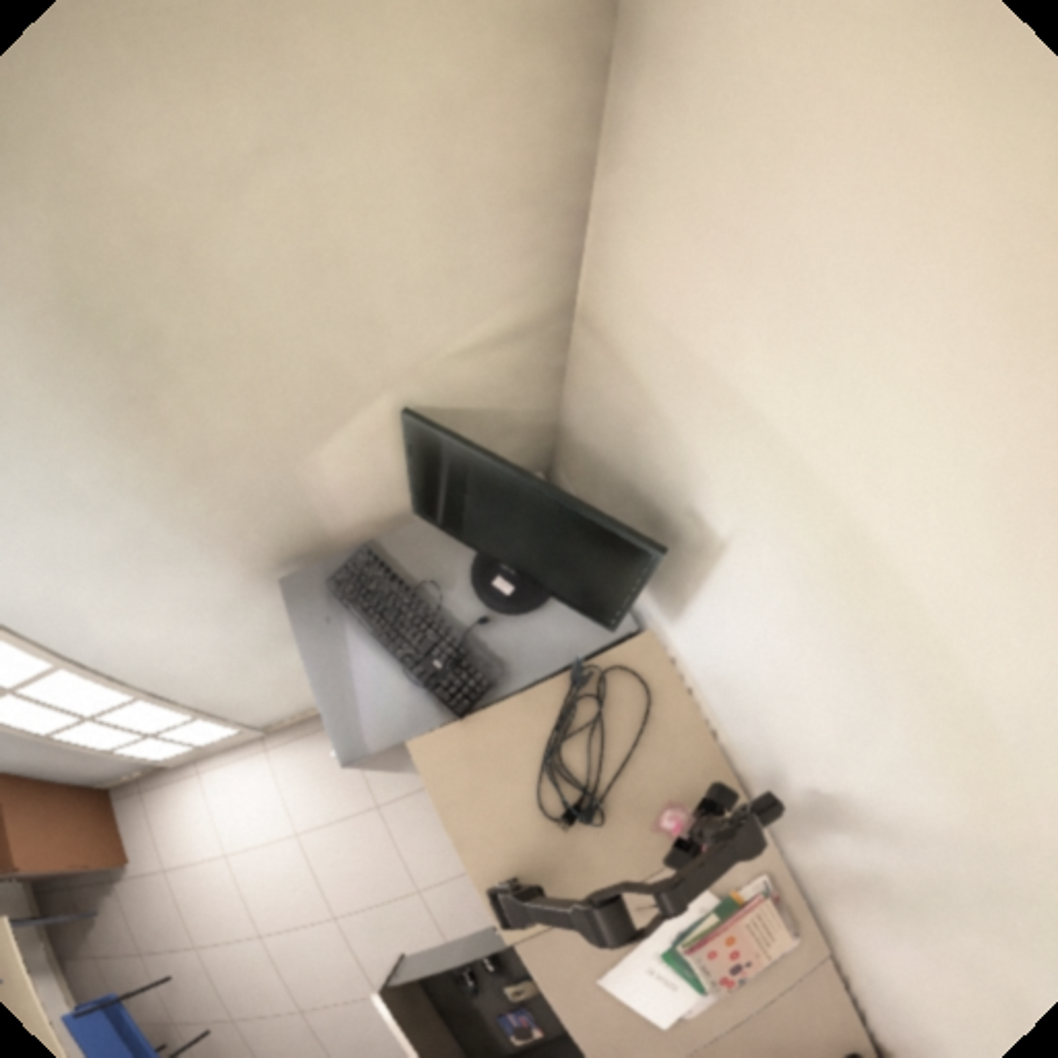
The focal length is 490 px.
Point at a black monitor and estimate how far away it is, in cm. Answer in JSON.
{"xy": [509, 538], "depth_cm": 93.8}
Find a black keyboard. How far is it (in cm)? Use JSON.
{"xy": [391, 620], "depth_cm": 101.5}
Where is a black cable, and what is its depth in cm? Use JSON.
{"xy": [573, 808], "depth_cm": 81.5}
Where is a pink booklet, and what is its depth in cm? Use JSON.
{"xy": [755, 939], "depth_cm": 68.3}
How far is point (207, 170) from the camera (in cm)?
36.2
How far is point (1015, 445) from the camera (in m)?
0.254
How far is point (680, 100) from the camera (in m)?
0.397
